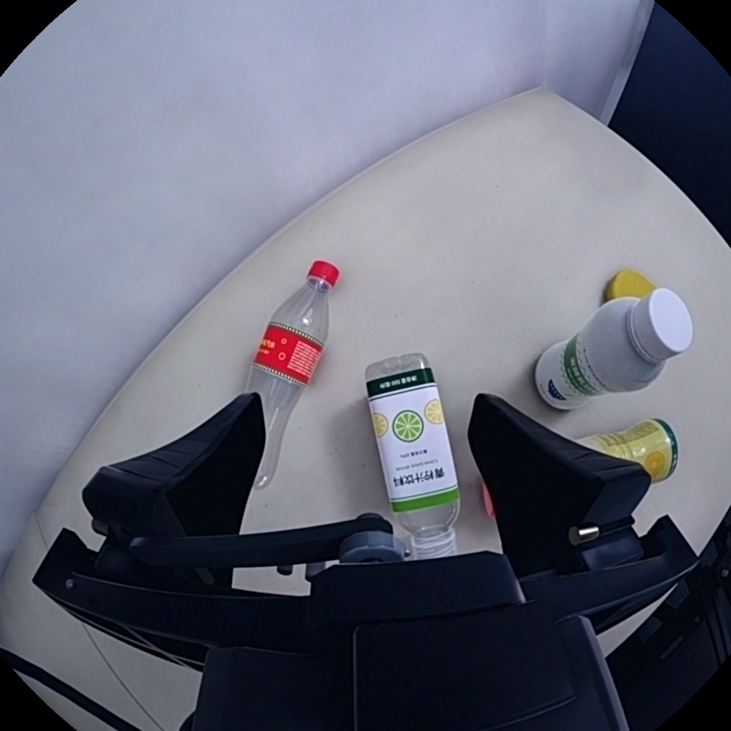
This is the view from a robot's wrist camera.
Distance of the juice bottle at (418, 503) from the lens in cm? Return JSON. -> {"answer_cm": 22.9}
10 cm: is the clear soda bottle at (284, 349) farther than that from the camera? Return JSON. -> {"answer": true}
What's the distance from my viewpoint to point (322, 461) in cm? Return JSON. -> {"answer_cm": 30.6}
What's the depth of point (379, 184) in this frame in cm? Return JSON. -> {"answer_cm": 37.4}
